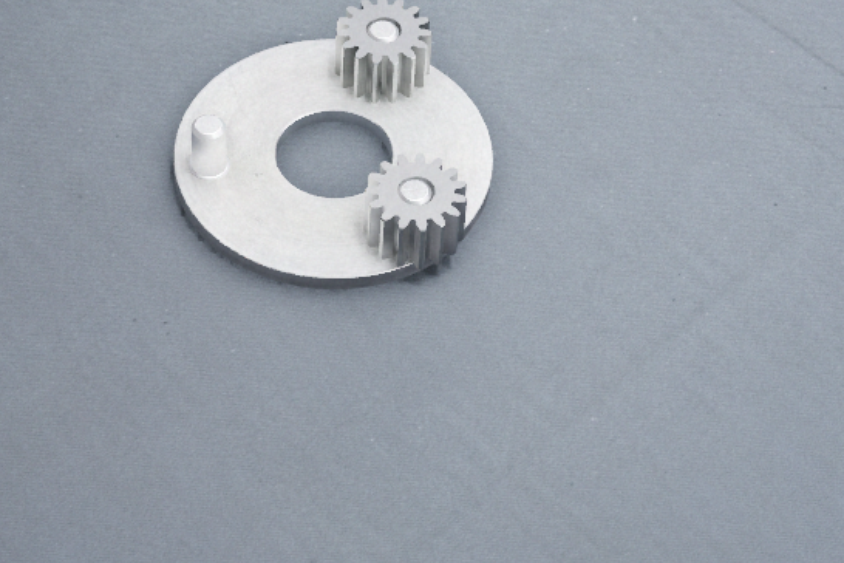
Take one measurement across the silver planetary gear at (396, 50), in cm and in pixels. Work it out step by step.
True size ≈ 4.2 cm
Opposite edges: (335, 48), (430, 52)
Size in the image = √((430 - 335)² + (52 - 48)²) = 95 px
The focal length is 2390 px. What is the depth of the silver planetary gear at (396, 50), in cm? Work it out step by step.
Distance from the camera = focal length · true size / size in the image = 2390 · 4.2 / 95 = 105.7 cm
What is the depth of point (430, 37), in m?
1.05
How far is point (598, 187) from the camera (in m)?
1.03
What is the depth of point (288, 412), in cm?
94.5
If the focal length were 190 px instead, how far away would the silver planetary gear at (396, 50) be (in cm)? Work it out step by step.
Distance from the camera = focal length · true size / size in the image = 190 · 4.2 / 95 = 8.4 cm
